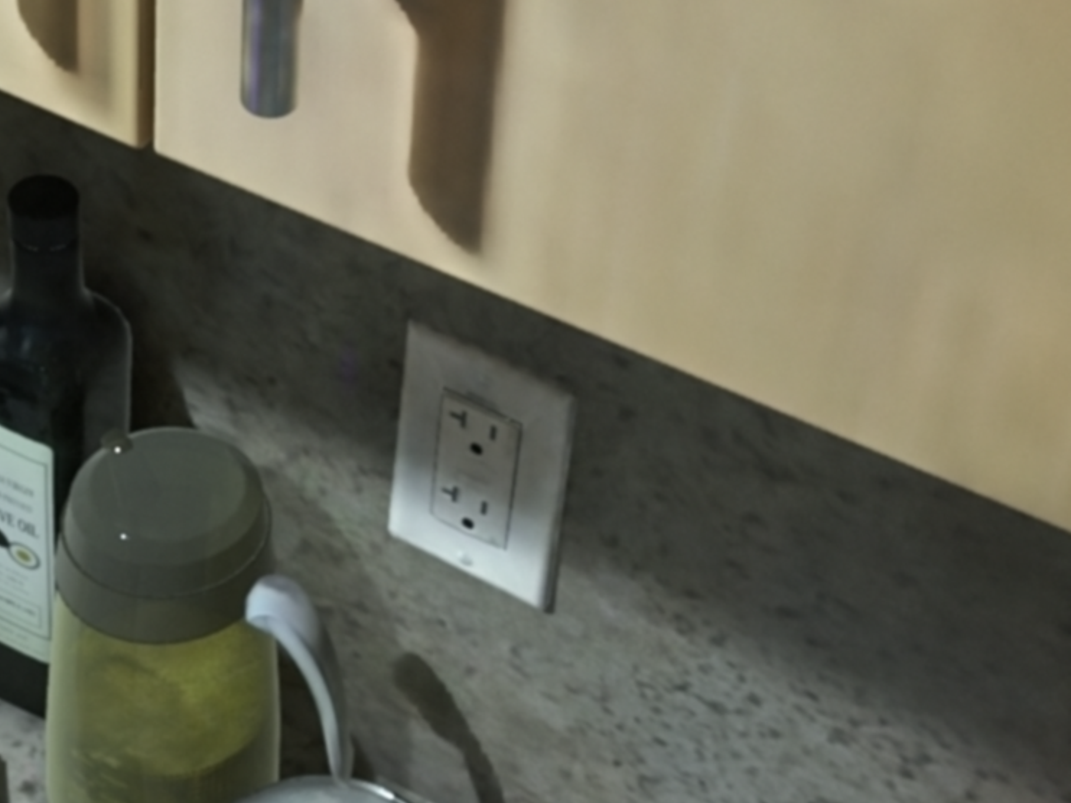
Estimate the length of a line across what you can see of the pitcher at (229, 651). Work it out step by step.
Actual size ≈ 11.6 cm
Endpoints: (50, 651), (334, 651)
Apparent size = 334 − 50 = 284 px
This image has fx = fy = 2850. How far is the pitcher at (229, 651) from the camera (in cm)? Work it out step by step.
Distance = focal length × actual size ÷ apparent size = 2850 × 11.6 ÷ 284 = 116.4 cm
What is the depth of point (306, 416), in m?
1.11
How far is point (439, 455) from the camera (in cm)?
107.5
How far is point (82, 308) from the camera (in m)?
1.11
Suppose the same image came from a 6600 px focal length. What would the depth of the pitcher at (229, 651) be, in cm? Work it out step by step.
Distance = focal length × actual size ÷ apparent size = 6600 × 11.6 ÷ 284 = 269.6 cm
